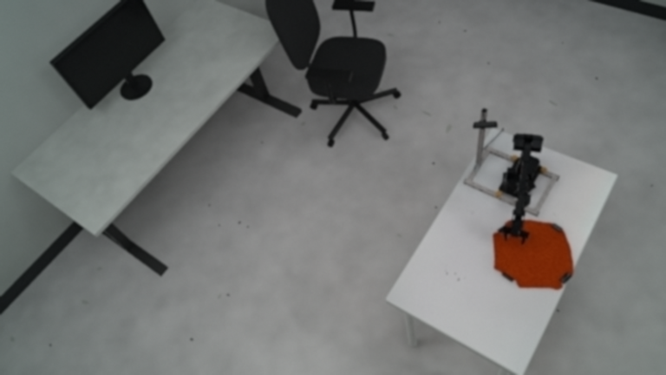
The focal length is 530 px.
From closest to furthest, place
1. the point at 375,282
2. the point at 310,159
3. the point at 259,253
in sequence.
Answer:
the point at 375,282 → the point at 259,253 → the point at 310,159

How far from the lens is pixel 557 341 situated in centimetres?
265.8

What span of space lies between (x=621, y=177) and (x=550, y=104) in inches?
25.90

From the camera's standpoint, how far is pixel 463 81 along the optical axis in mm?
3663

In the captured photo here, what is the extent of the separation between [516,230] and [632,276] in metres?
1.18

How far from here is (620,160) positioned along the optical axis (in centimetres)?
313.9

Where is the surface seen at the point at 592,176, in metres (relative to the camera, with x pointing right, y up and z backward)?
(1.134, 0.047, -2.299)

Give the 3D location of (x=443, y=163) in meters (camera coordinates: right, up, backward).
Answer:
(0.700, 0.151, -3.331)

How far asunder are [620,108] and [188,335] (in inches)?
117.49

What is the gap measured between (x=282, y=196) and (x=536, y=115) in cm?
172.5

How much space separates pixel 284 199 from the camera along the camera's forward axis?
3387 mm

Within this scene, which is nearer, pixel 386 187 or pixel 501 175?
pixel 501 175

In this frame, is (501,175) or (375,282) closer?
(501,175)

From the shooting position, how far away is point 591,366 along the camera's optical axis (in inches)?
101.21

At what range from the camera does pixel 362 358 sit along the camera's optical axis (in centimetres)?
277.1

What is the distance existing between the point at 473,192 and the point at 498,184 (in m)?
0.12

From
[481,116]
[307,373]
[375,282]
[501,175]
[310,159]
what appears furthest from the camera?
[310,159]

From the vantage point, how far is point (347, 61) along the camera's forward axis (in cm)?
327.7

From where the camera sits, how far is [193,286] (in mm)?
3160

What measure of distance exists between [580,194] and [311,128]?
6.246 feet

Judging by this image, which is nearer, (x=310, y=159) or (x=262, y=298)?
(x=262, y=298)

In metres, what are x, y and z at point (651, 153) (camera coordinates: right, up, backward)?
(1.894, 0.204, -3.130)

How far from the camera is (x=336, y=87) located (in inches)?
125.06
